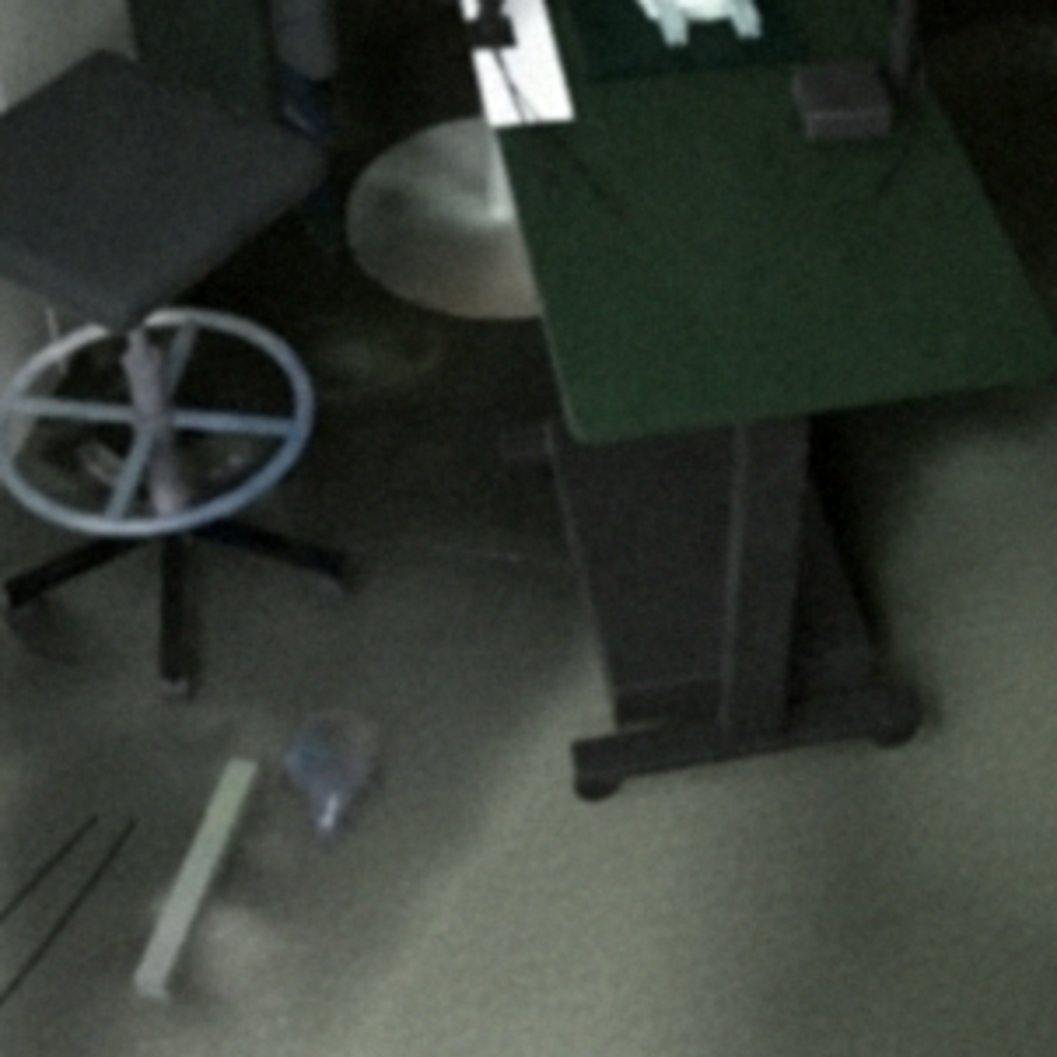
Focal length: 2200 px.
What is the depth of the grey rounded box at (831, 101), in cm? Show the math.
True span ≈ 12.1 cm
Edge pixels: (798, 105), (888, 96)
Span in pixels = √((888 − 798)² + (105 − 96)²) = 90 px
Distance from the camera = focal length × true span / span in pixels = 2200 × 12.1 / 90 = 295.8 cm
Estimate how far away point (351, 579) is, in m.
3.618
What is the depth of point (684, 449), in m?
3.636
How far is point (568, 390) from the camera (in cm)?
255.6
